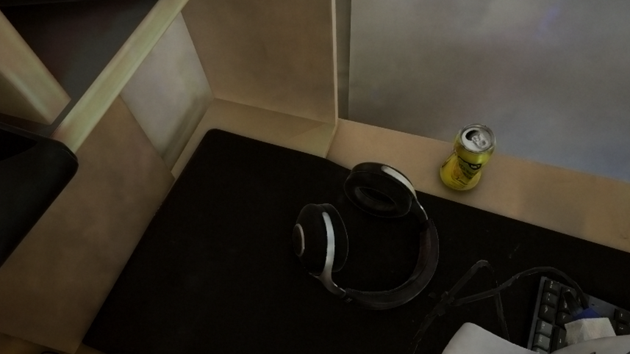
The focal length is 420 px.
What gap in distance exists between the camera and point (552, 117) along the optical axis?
106.8 centimetres

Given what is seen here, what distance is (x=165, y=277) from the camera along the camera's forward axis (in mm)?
648

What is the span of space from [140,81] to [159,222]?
225 millimetres

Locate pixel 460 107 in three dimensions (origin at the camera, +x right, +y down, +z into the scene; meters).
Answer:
(0.395, -0.188, 1.144)

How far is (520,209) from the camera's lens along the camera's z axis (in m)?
0.696

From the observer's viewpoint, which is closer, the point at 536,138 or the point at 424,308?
the point at 424,308

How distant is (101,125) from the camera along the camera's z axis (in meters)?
0.546

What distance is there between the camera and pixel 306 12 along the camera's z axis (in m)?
0.598

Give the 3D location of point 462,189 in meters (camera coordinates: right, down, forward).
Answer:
(0.247, 0.021, 0.700)

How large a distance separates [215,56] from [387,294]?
0.483 metres

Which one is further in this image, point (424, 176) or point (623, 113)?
point (623, 113)

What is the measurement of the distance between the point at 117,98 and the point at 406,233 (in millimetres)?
462

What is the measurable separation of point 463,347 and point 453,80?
33.94 inches

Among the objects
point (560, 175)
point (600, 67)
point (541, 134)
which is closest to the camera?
point (560, 175)

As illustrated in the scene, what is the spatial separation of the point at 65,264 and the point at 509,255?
2.058 ft

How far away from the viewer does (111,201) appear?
596 millimetres

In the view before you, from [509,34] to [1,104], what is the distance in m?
0.960

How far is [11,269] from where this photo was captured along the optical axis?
46.7cm

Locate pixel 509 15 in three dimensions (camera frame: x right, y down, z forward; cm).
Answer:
(40.8, -33.9, 88.5)

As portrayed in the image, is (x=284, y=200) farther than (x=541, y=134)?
No

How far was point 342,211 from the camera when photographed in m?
0.706

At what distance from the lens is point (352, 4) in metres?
0.990

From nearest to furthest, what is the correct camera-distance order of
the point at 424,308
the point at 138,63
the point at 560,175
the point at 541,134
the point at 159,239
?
the point at 138,63 < the point at 424,308 < the point at 159,239 < the point at 560,175 < the point at 541,134
